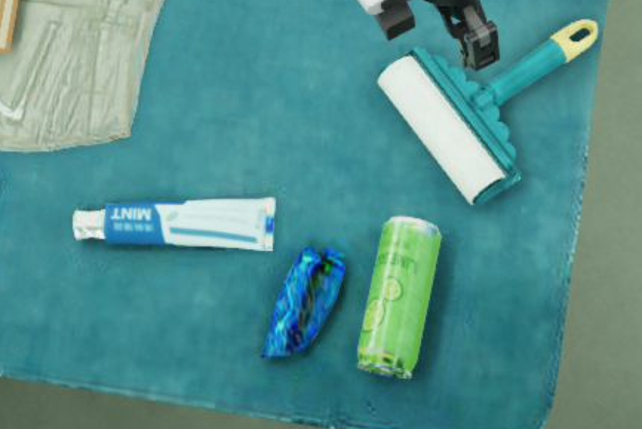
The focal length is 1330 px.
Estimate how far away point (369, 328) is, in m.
1.26
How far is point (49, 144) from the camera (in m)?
1.39
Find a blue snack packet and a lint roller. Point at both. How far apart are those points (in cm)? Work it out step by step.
Blue snack packet: pixel (295, 318), depth: about 129.7 cm
Lint roller: pixel (439, 98), depth: about 132.8 cm
Difference in the image plane: about 25.8 cm
Depth difference = 132.8 - 129.7 = 3.1 cm
Total distance = sqrt(difference in the image plane^2 + depth difference^2) = sqrt(25.8^2 + 3.1^2) = 26.0 cm
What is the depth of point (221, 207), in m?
1.34
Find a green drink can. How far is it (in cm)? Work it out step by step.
Location: (386, 305)
Edge pixels: (383, 375), (414, 218)
Size in pixels = sqrt((414 - 383)^2 + (375 - 218)^2) = 160 px
Physical size: about 15.3 cm
Distance from the camera = focal length * physical size / size in pixels = 1330 * 15.3 / 160 = 127.2 cm
